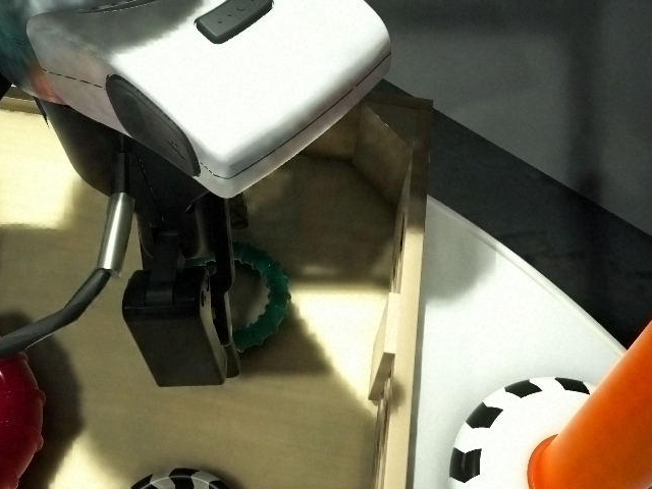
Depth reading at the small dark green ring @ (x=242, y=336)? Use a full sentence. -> The camera depth at the small dark green ring @ (x=242, y=336) is 40.2 cm.
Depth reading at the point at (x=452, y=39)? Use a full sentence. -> The camera depth at the point at (x=452, y=39) is 183.8 cm.
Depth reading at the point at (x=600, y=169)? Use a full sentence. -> The camera depth at the point at (x=600, y=169) is 182.6 cm.
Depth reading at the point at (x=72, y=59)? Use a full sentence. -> The camera depth at the point at (x=72, y=59) is 21.8 cm.
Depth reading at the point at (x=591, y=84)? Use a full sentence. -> The camera depth at the point at (x=591, y=84) is 169.8 cm.
